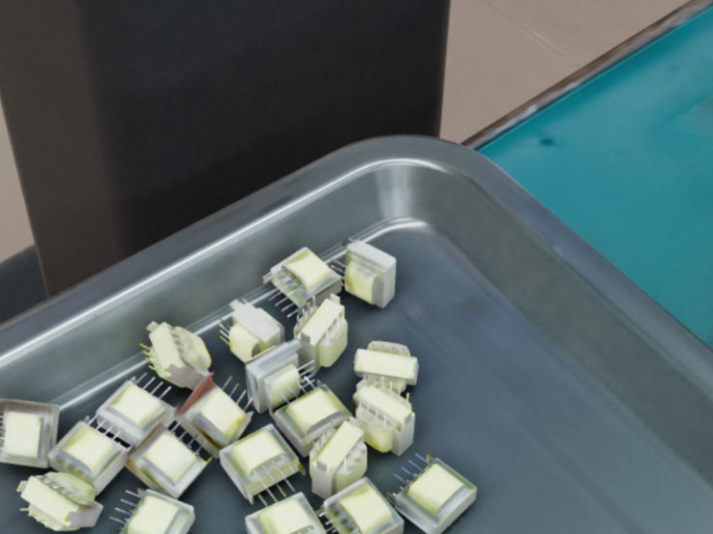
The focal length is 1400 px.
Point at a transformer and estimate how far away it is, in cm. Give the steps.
Location: (246, 465)
Edges: (236, 485), (291, 448)
Size in the image = sqrt((291 - 236)**2 + (485 - 448)**2) = 66 px
Physical size ~ 1.8 cm
Depth = focal length * physical size / size in the image = 1400 * 1.8 / 66 = 38.2 cm
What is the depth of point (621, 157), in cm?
47.9
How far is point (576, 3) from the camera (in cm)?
166.7
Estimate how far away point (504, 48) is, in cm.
162.0
